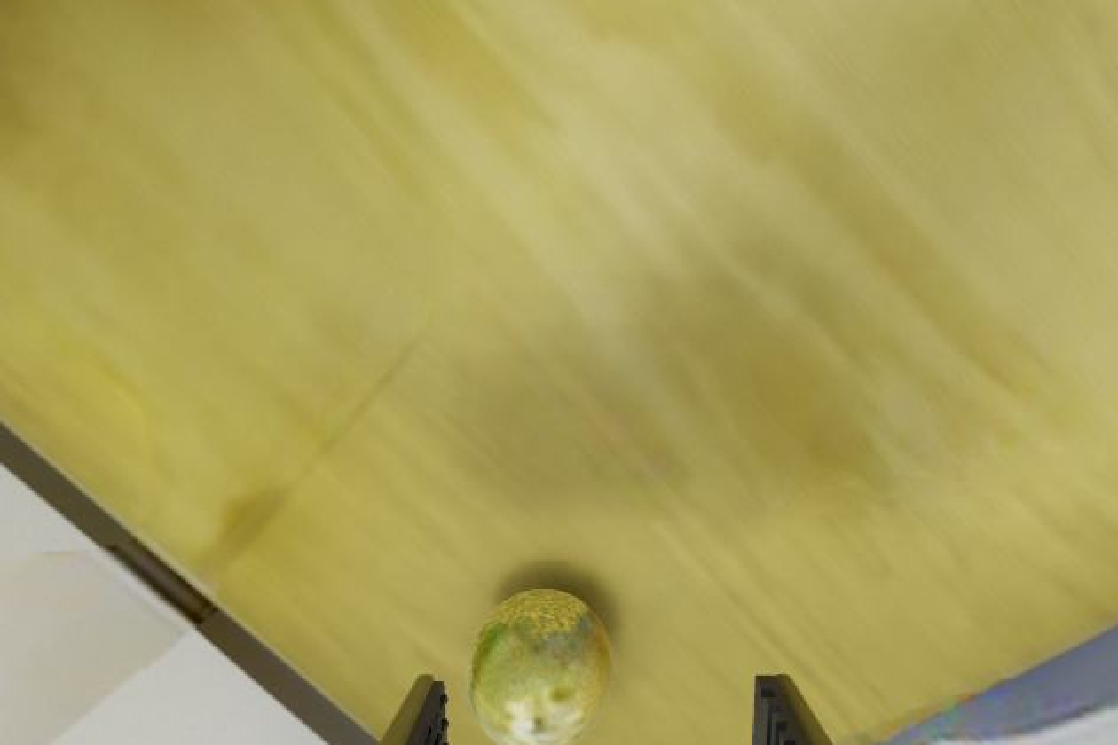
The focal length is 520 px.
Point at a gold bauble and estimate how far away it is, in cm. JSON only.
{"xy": [513, 674], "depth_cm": 15.8}
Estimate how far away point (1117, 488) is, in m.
0.162
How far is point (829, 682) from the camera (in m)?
0.197
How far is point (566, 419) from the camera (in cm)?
18.0
